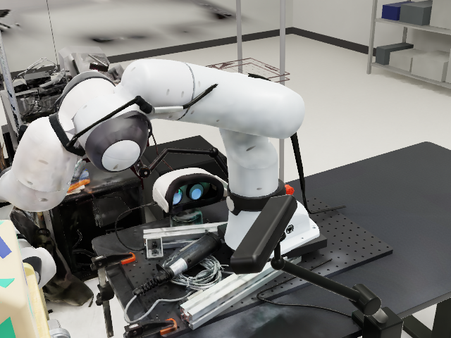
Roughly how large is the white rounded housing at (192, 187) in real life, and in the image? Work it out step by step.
Physical size ≈ 19.8 cm
Edges: (153, 197), (223, 180)
Apparent size = √((223 − 153)² + (197 − 180)²) = 72 px
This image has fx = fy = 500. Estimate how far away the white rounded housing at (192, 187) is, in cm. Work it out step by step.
Depth = focal length × physical size / apparent size = 500 × 19.8 / 72 = 137.5 cm
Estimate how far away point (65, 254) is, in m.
2.224
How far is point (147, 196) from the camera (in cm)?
283.4
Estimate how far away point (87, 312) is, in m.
2.142
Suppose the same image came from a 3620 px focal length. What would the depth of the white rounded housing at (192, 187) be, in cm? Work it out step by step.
Depth = focal length × physical size / apparent size = 3620 × 19.8 / 72 = 995.5 cm
